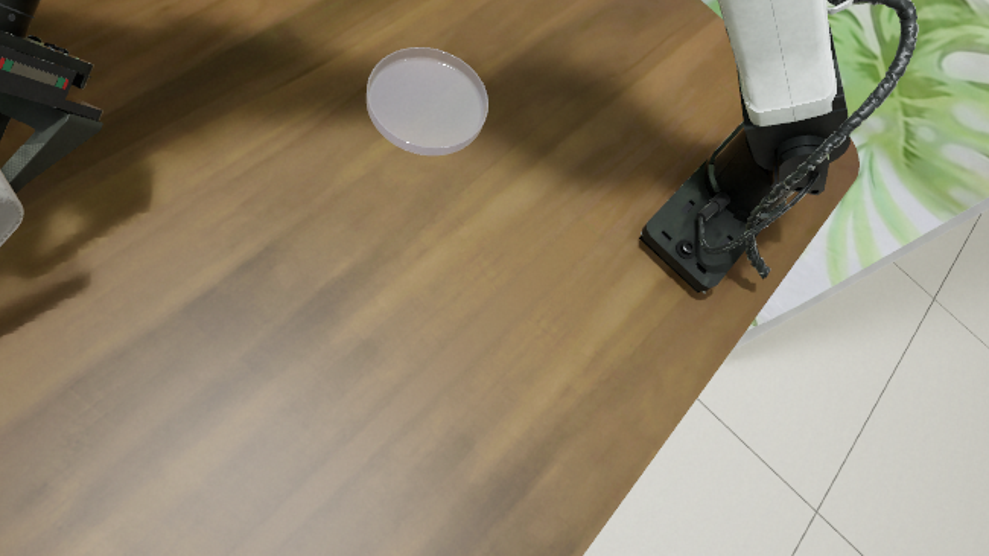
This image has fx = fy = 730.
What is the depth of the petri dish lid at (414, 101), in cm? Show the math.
Real size ≈ 9.2 cm
Edges: (366, 101), (488, 101)
Apparent size = 488 - 366 = 122 px
Distance from the camera = focal length * real size / apparent size = 730 * 9.2 / 122 = 55.0 cm
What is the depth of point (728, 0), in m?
0.375
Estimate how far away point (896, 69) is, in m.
0.418
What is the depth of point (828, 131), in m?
0.465
